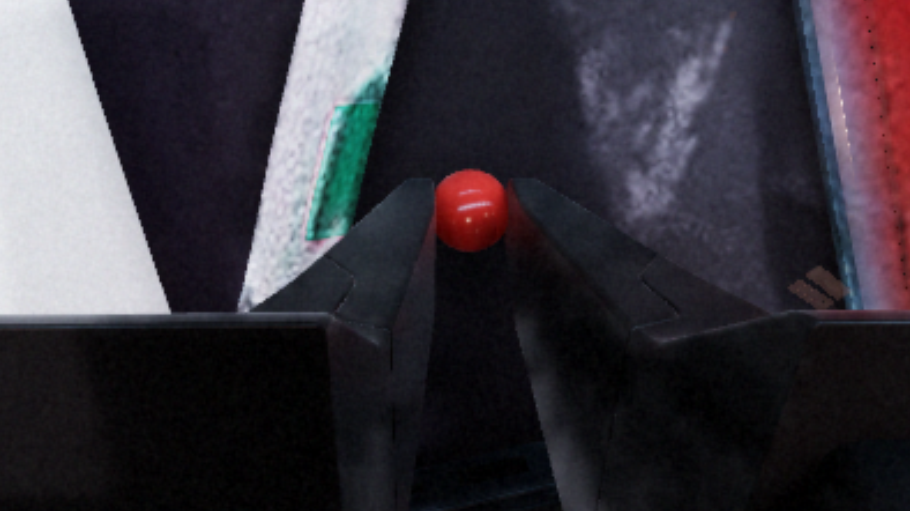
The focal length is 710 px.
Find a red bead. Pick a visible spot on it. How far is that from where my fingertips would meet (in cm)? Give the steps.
Where the fingertips would meet: at (466, 210), depth ≈ 11.4 cm
Red bead: at (474, 227), depth ≈ 10.6 cm
Forward = object depth - fingertip depth = 10.6 - 11.4 = -0.8 cm
Right of the fingertips ≈ 0.1 cm
Down from the fingertips ≈ 0.3 cm
Total distance = √(forward² + right² + down²) = √((-0.8)² + 0.1² + 0.3²) = 0.9 cm
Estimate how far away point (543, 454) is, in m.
0.13
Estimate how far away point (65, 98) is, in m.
0.13
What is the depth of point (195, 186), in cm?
12.9
